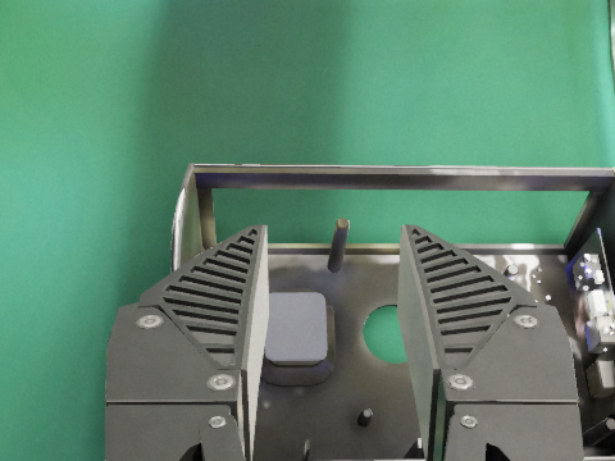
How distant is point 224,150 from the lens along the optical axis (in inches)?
17.04

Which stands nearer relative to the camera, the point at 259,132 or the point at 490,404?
the point at 490,404

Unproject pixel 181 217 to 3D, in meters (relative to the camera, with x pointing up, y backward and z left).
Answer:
(0.005, -0.332, 0.052)

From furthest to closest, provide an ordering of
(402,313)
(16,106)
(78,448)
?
(16,106), (78,448), (402,313)

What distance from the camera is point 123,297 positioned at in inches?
15.41

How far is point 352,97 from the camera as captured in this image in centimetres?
45.3

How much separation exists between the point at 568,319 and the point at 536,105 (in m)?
0.13

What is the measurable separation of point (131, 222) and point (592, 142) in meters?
0.25

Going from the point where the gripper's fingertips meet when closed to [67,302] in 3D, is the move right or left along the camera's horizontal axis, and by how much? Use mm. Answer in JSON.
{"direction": "left", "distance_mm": 122}

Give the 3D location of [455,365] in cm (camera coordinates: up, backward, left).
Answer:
(-2.6, -15.6, -2.9)

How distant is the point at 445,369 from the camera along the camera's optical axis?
0.15 meters

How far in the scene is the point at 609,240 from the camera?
368 millimetres

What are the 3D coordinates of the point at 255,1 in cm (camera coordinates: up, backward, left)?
(13.6, -48.2, 3.1)

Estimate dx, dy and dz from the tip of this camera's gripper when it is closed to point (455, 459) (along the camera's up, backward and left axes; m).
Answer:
(-0.026, 0.088, -0.017)

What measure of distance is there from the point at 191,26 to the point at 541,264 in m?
0.24

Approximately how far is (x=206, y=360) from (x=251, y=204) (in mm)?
263

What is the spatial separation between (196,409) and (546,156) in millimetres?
341

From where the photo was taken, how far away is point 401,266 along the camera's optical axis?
213 millimetres

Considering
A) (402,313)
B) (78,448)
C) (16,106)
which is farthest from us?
(16,106)

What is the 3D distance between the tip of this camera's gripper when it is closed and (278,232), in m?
0.19

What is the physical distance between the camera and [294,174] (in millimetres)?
355

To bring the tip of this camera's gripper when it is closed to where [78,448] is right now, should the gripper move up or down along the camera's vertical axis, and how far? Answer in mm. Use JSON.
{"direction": "down", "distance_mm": 85}

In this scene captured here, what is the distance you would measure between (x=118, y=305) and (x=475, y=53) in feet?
0.82

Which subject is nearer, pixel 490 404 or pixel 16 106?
pixel 490 404

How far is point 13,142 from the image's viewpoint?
428 mm

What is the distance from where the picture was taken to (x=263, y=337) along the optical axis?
20.5 centimetres
